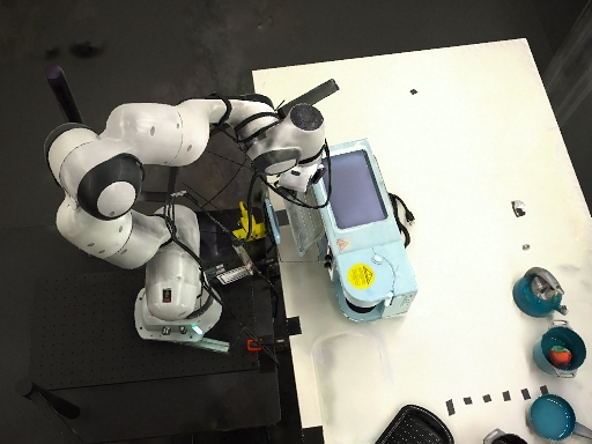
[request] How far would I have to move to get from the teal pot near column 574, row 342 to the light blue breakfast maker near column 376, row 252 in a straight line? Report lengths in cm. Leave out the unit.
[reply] 58
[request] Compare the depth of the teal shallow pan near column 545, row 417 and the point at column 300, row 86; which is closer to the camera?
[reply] teal shallow pan near column 545, row 417
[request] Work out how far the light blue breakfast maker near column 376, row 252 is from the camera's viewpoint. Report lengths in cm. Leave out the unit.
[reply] 163
